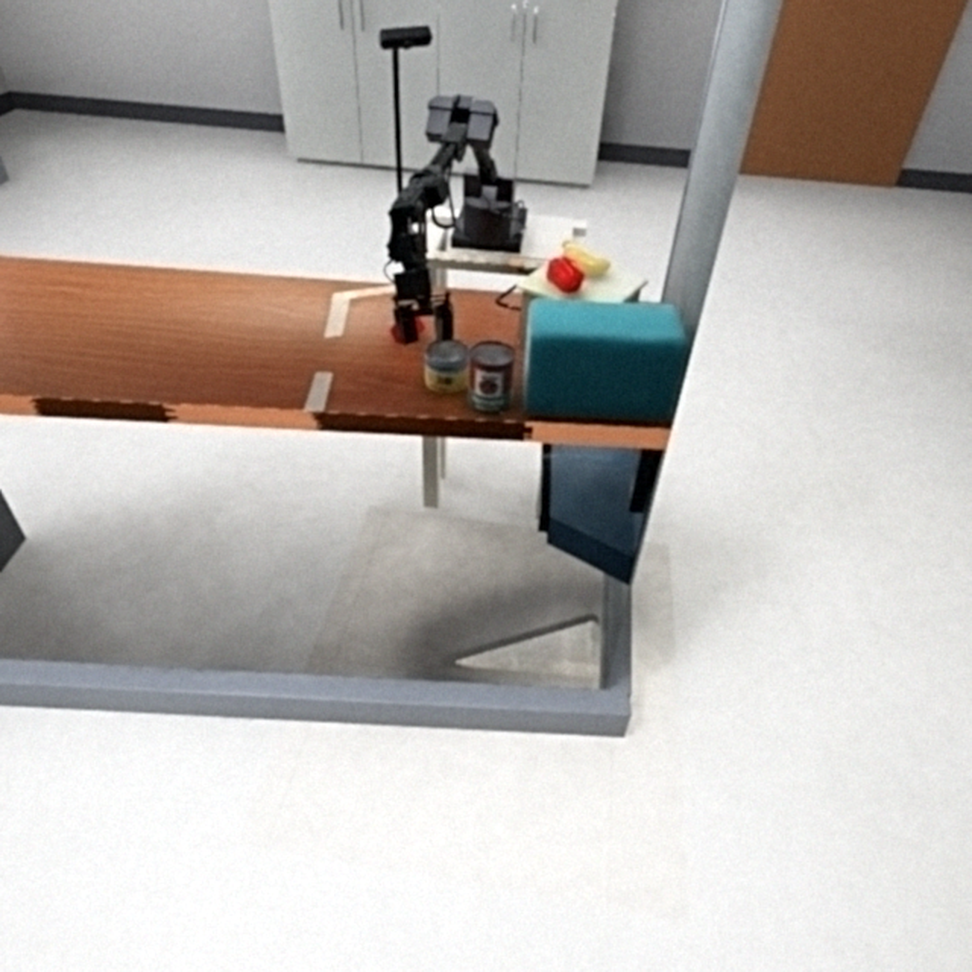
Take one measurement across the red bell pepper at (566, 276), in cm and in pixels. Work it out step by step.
Real span ≈ 6.4 cm
Opposite edges: (550, 259), (579, 289)
Span in pixels = √((579 − 550)² + (289 − 259)²) = 42 px
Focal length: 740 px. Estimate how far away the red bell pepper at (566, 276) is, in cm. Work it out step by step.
Depth = focal length × real span ÷ span in pixels = 740 × 6.4 ÷ 42 = 112.8 cm
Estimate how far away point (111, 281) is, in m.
1.32
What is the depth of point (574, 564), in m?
1.86
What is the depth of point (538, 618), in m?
1.73
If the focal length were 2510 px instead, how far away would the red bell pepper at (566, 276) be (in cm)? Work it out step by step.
Depth = focal length × real span ÷ span in pixels = 2510 × 6.4 ÷ 42 = 382.5 cm
